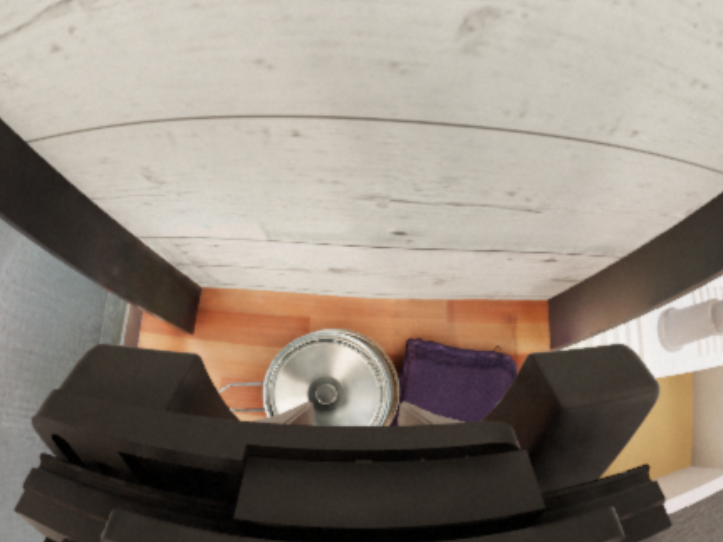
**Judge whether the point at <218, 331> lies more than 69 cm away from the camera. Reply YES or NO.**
NO

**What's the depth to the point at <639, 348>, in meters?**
Around 0.31 m.

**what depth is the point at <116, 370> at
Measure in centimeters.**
Somewhere near 4 cm.

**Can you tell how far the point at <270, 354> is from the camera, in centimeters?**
Approximately 30 cm.

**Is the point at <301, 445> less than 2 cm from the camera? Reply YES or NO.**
NO

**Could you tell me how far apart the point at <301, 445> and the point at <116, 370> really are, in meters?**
Estimated: 0.03 m.

